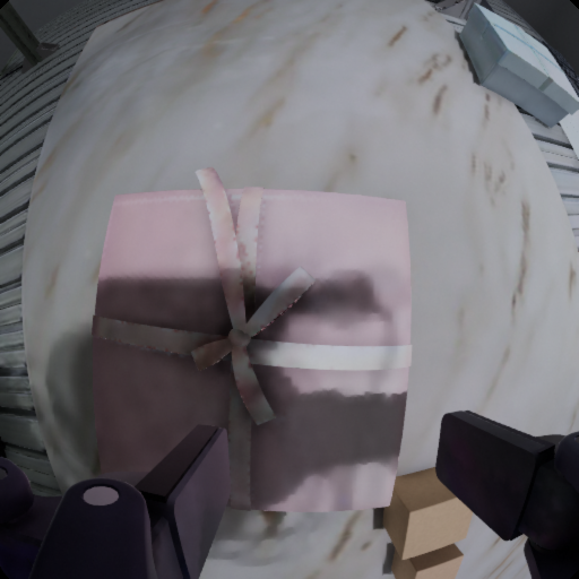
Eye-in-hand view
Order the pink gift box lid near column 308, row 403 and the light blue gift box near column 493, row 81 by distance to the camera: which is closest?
The pink gift box lid.
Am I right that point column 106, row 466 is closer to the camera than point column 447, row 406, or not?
Yes.
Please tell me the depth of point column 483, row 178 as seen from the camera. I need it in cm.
About 20.3 cm.
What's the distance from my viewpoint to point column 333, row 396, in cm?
About 10.8 cm.
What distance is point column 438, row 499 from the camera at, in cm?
About 12.4 cm.
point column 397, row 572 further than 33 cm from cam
No.
